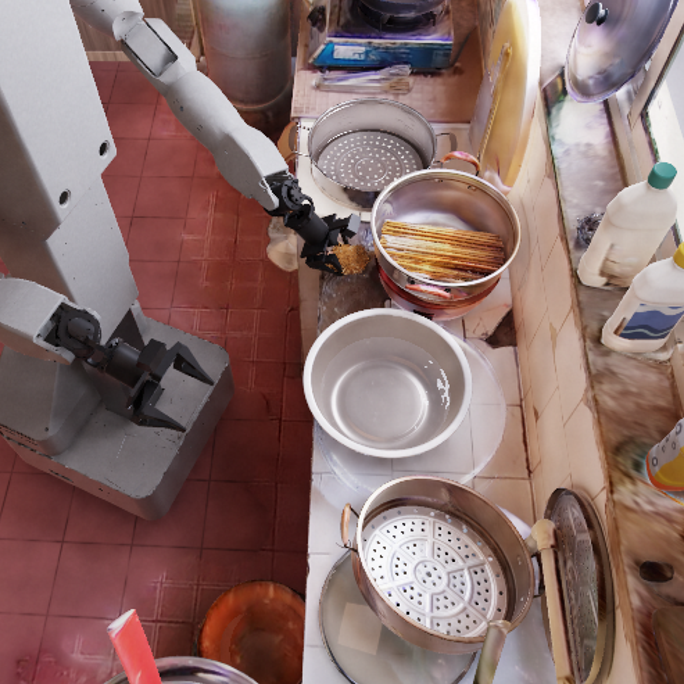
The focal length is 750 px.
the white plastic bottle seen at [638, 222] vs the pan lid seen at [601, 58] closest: the white plastic bottle
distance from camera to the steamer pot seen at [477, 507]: 4.4 ft
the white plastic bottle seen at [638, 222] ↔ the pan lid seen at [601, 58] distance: 1.3 ft
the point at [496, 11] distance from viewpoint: 6.2 ft
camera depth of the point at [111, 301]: 5.2 ft
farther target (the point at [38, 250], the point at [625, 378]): the point at [38, 250]
